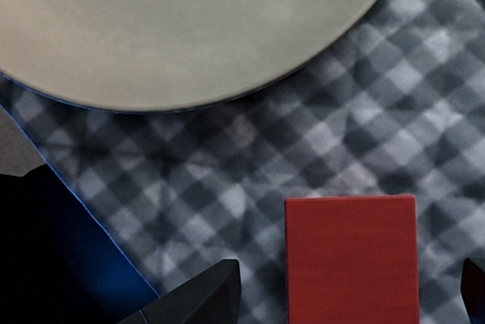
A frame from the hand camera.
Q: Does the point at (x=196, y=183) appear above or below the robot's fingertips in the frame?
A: above
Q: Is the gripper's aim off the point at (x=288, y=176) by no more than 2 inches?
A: yes
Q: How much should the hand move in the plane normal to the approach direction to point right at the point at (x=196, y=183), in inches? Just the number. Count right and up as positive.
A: [-2.1, 0.3]
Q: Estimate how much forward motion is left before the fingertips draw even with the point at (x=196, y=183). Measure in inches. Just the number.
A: 2.2
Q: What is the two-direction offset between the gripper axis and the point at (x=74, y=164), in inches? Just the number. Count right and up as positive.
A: [-4.1, 0.5]
